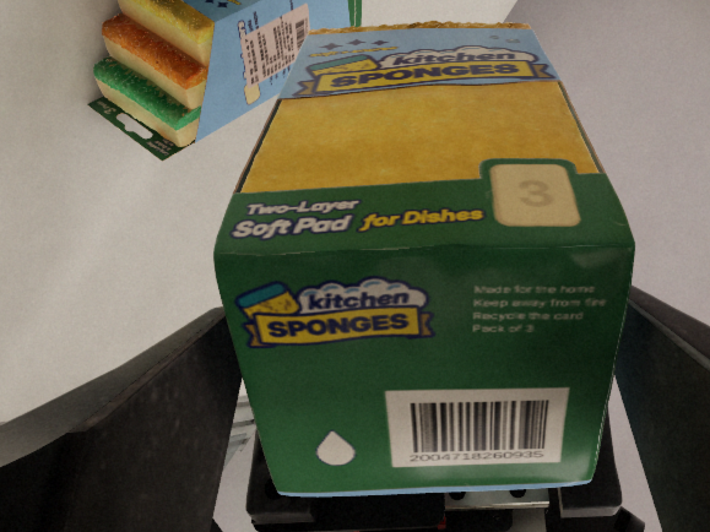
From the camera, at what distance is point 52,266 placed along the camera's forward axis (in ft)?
1.444

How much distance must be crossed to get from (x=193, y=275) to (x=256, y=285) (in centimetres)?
46.4

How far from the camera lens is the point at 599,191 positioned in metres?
0.109

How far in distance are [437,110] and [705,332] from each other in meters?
0.072

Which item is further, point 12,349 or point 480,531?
point 12,349

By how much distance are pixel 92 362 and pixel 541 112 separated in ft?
1.537

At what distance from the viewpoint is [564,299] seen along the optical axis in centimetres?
10.5

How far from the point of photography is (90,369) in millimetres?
529

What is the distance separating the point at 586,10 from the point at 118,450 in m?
0.792

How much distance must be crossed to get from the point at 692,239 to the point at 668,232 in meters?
0.025

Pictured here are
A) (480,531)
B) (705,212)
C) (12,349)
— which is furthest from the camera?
(705,212)

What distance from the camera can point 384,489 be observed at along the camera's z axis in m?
0.141

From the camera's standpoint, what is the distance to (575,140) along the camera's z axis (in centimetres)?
12.8

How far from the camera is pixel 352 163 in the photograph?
0.409ft

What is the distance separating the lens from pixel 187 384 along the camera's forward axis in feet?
0.396

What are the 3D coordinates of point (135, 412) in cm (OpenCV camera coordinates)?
(-3.2, 2.1, 10.2)

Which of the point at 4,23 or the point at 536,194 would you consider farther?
the point at 4,23

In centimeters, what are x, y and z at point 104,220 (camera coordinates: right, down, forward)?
(-16.4, -3.2, 44.9)

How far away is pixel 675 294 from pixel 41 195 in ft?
1.952

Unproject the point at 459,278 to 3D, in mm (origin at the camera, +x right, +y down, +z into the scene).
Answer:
(18, 2, 104)

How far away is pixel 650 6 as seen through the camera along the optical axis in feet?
2.312

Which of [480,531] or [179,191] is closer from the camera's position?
[480,531]

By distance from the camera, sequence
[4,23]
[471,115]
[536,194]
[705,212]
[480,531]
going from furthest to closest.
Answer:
[705,212], [4,23], [480,531], [471,115], [536,194]
